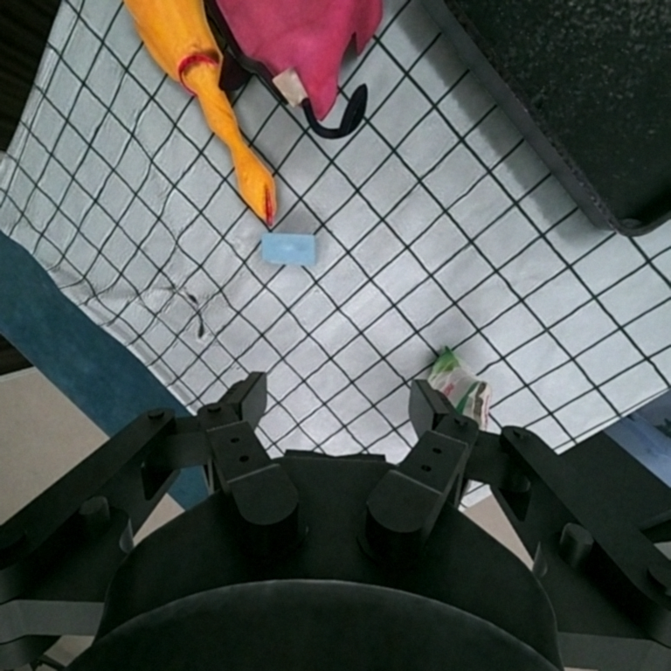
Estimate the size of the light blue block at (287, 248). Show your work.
True size ~ 5.0 cm
Edge pixels: (261, 247), (315, 250)
Size in pixels = sqrt((315 - 261)**2 + (250 - 247)**2) = 54 px
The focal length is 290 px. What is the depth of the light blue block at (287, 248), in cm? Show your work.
Distance from the camera = focal length * true size / size in pixels = 290 * 5.0 / 54 = 26.9 cm
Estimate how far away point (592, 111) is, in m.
0.236
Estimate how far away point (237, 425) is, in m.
0.089
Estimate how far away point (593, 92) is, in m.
0.234
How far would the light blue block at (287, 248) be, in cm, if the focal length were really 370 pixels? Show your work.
Distance from the camera = focal length * true size / size in pixels = 370 * 5.0 / 54 = 34.3 cm
